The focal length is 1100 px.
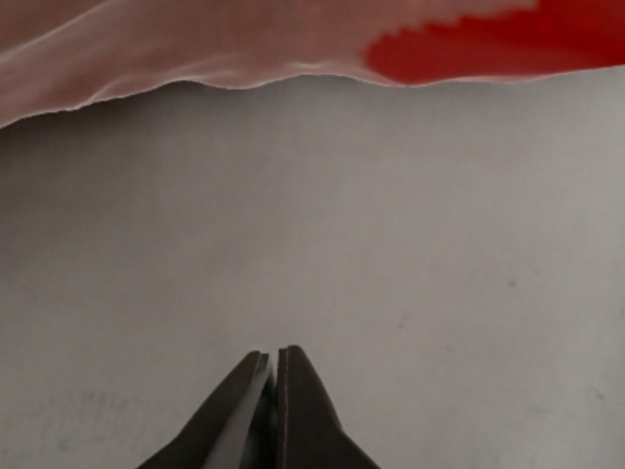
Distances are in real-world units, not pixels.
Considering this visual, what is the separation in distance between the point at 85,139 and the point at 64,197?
0.040ft

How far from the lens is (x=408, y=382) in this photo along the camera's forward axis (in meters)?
0.212

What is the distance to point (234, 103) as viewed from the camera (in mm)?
219

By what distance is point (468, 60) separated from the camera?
0.609 ft

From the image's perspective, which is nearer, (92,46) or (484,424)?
(92,46)

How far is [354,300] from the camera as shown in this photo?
0.214 meters

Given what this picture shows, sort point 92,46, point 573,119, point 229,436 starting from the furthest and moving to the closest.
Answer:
point 573,119 → point 92,46 → point 229,436

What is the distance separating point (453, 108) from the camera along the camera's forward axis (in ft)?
0.736

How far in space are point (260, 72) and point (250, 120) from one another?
0.026 metres

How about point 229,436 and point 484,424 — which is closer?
point 229,436

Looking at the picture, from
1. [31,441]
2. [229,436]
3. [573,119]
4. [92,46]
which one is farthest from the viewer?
[573,119]

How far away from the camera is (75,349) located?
0.674 feet

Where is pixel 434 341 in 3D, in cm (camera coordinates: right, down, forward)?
(2.4, 2.1, 21.4)

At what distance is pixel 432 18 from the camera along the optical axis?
0.178m

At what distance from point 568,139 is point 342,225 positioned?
51 mm

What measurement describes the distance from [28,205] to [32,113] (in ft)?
0.075

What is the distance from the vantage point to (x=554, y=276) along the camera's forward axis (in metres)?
0.220

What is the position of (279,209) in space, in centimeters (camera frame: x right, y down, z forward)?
(-0.6, -0.5, 21.6)

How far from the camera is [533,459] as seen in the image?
0.212 m

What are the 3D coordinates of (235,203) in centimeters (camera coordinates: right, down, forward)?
(-1.5, -0.6, 21.5)

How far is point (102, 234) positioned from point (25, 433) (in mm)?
39

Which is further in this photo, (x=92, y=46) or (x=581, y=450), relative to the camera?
(x=581, y=450)

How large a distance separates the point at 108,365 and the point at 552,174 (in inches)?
3.79
